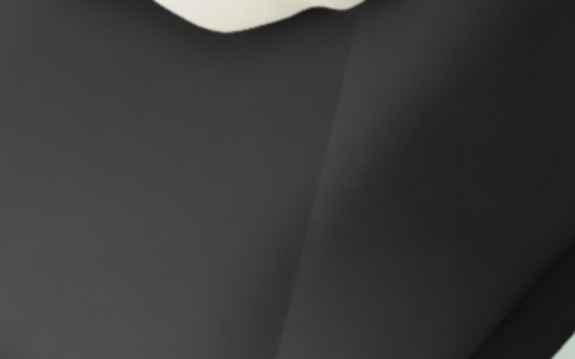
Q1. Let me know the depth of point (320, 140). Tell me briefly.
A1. Roughly 158 mm from the viewpoint.

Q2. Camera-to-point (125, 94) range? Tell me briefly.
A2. The depth is 160 mm.

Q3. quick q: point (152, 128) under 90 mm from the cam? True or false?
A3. false

